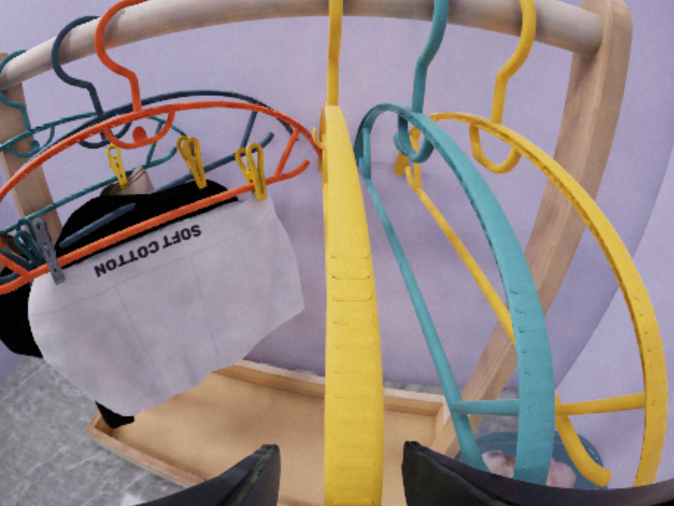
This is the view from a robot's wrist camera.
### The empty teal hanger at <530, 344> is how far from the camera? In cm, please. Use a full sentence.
From where the picture was taken, the empty teal hanger at <530, 344> is about 8.3 cm away.

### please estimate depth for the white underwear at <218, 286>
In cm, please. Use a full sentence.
Seen from the camera, the white underwear at <218, 286> lies at a depth of 32.5 cm.

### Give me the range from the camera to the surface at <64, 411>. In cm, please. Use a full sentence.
The camera sees the surface at <64, 411> at a depth of 47.4 cm.

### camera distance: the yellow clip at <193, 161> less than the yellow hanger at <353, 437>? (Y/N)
N

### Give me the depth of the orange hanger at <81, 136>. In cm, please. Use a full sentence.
The distance from the camera to the orange hanger at <81, 136> is 18.4 cm.

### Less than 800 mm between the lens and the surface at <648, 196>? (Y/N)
Y

